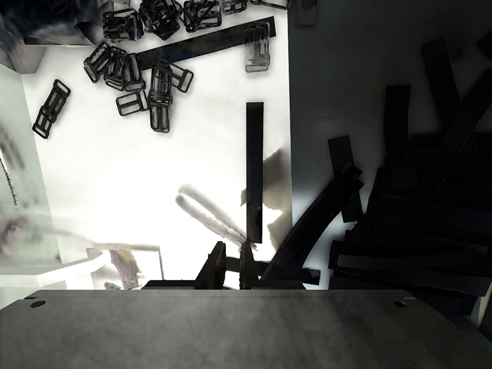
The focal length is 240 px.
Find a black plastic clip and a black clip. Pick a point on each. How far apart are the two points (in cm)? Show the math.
Black plastic clip: at (183, 77), depth ≈ 23.3 cm
Black clip: at (153, 104), depth ≈ 23.9 cm
Offset in the image plane ≈ 4.0 cm
Depth offset = 23.9 - 23.3 = 0.6 cm
Distance = √(offset in the image plane² + depth offset²) = √(4.0² + 0.6²) = 4.0 cm
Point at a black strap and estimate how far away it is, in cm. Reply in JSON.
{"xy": [177, 53], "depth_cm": 23.3}
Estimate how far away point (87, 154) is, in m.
0.278
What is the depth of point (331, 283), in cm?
23.9
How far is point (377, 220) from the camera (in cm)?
21.6
